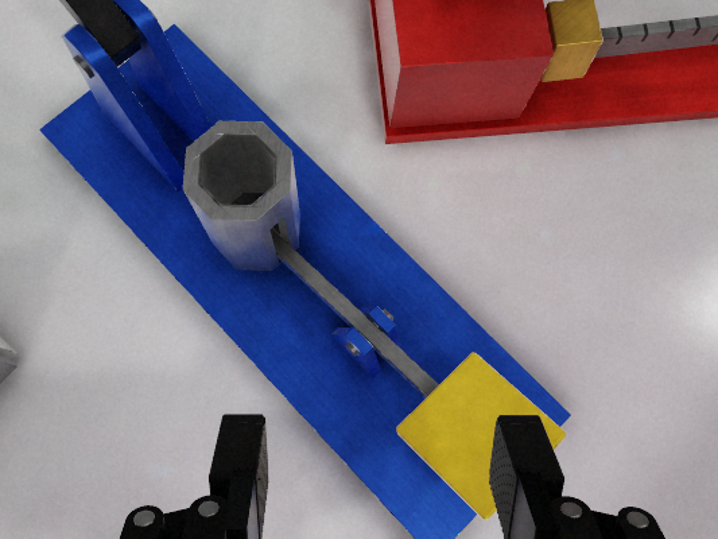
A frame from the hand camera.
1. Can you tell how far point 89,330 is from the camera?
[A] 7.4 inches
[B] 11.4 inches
[B]
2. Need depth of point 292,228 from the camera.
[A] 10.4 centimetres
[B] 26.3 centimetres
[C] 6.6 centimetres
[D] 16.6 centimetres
[B]
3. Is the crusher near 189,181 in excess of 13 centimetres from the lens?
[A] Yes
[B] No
[A]
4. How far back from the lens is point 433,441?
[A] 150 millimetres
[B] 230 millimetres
[B]
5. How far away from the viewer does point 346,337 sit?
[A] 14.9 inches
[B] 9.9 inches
[B]
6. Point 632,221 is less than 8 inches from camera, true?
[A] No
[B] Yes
[A]
